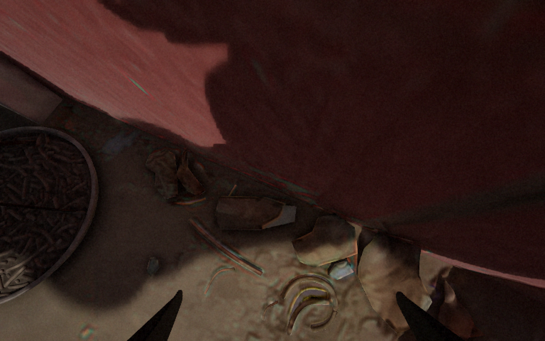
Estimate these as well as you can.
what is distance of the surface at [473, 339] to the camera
About 16.9 centimetres.
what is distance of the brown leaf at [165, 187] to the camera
About 20.2 centimetres.
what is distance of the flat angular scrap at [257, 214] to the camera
About 19.2 centimetres.
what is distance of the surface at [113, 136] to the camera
About 22.5 centimetres.
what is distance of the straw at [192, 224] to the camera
About 19.5 centimetres.
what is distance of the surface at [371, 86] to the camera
About 5.9 centimetres.
